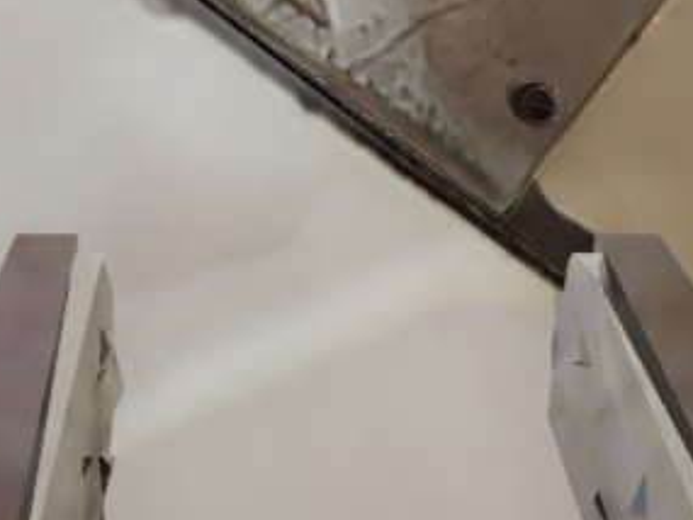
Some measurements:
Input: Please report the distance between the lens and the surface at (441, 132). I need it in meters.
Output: It's roughly 0.150 meters from the lens.
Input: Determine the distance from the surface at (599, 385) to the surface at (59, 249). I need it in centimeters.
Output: That's roughly 3.7 centimeters.
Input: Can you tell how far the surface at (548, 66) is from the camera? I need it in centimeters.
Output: Roughly 15.3 centimeters from the viewpoint.
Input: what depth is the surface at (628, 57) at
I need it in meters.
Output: The depth is 0.155 meters.
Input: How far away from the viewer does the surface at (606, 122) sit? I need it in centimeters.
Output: It's about 15.3 centimeters away.
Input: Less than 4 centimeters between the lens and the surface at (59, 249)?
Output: no
